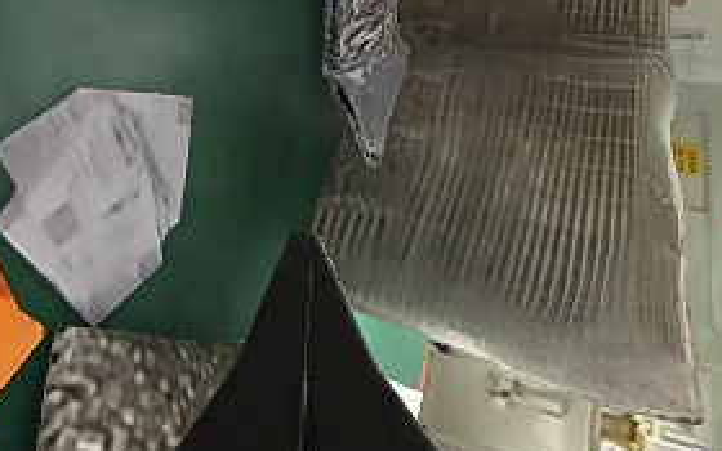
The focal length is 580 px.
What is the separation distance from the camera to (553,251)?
1.723ft

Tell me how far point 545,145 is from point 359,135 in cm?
16.9

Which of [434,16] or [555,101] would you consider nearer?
[555,101]

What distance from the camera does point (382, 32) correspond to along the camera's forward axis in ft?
1.558

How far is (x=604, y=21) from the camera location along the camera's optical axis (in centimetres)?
57.9

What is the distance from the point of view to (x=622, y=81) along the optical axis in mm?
565

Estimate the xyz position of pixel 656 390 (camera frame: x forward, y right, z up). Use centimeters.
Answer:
(54.9, 24.3, -12.8)

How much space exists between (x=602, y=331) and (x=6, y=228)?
1.560ft

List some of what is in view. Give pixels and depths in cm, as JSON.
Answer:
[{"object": "light grey paper", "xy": [88, 235], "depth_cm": 27.1}]

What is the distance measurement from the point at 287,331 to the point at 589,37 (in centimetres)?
58.8

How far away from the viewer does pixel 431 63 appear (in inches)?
22.34

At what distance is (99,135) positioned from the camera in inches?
10.29

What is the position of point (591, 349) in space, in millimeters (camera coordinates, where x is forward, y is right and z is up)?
(543, 192, -95)

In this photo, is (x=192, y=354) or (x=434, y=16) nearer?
(x=192, y=354)

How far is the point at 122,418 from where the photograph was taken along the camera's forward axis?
28.2 centimetres

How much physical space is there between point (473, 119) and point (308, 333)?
48.5 centimetres

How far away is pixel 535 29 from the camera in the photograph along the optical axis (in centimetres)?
56.8
